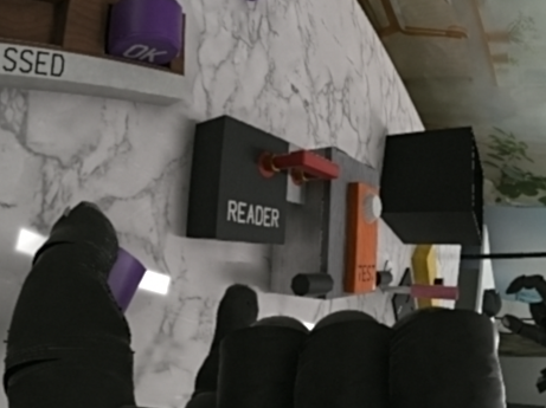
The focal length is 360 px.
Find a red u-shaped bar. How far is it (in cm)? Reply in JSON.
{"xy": [306, 166], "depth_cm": 25.2}
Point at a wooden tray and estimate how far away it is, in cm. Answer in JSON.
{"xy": [43, 33], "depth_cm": 15.7}
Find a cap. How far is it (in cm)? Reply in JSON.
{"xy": [141, 25], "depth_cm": 16.9}
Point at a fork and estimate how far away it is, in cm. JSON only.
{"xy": [449, 296], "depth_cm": 46.6}
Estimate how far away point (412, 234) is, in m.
0.568
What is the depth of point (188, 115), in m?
0.257
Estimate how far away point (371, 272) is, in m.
0.335
